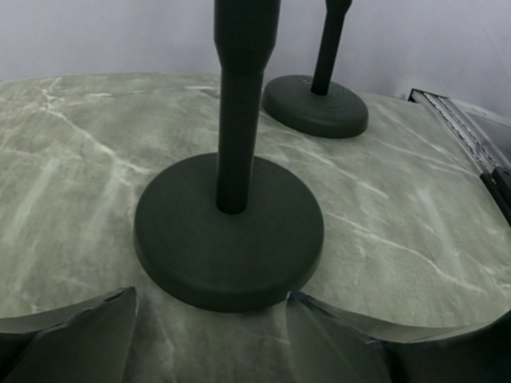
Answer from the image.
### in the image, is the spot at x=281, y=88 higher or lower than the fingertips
higher

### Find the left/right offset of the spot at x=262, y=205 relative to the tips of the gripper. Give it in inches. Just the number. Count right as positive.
+1.1

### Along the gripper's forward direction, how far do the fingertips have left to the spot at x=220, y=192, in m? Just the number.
0.053

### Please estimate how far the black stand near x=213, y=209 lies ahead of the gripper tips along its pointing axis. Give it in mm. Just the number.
55

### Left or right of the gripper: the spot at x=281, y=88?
right

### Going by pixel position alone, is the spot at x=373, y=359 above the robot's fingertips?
no

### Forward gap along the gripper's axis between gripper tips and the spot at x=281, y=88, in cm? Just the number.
21.7

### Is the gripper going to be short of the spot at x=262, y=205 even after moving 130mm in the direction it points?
no

